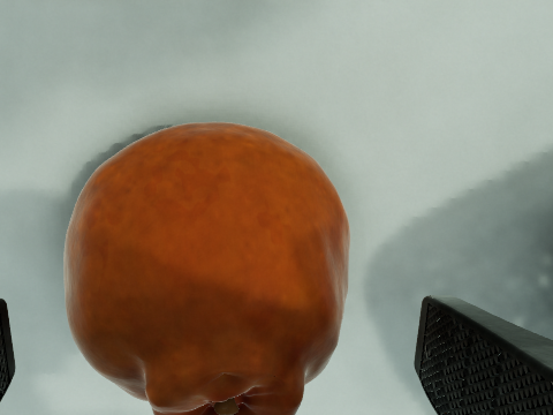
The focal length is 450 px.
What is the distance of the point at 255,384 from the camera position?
98mm

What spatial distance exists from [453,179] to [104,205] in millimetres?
116

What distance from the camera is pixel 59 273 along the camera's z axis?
0.16 metres

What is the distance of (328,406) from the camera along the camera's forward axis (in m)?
0.22

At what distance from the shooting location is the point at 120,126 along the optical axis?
0.14 metres

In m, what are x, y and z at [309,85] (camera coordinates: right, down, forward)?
(0.010, -0.037, 0.139)

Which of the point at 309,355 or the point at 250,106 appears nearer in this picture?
the point at 309,355

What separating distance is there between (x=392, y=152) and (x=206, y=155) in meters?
0.07

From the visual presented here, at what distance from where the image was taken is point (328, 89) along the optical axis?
0.14 m

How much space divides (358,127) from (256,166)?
46 mm

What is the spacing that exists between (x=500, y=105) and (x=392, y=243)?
5.9 cm

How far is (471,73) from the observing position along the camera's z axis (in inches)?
5.66

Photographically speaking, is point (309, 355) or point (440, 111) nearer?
point (309, 355)

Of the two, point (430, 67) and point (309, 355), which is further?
point (430, 67)

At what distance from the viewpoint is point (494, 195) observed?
0.550ft

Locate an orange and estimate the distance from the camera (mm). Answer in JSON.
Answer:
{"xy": [235, 263], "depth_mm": 101}

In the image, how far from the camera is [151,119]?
0.14 meters

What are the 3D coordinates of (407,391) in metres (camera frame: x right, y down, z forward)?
(0.061, 0.086, 0.218)
